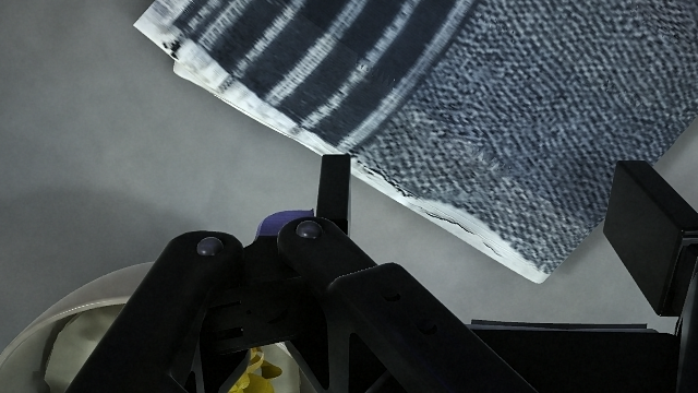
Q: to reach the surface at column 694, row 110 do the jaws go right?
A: yes
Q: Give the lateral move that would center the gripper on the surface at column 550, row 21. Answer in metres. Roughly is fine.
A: 0.05 right
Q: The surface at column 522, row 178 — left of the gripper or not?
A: no
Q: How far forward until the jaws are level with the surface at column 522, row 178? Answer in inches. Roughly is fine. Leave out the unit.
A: 4
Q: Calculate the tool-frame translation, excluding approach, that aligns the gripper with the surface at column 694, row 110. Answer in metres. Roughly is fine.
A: 0.11 right / 0.02 down
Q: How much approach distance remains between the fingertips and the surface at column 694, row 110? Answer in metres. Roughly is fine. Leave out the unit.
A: 0.11
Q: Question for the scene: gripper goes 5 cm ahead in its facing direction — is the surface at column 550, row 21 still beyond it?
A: yes
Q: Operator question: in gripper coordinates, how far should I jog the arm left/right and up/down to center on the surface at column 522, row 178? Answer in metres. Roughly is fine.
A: 0.04 right / 0.05 down
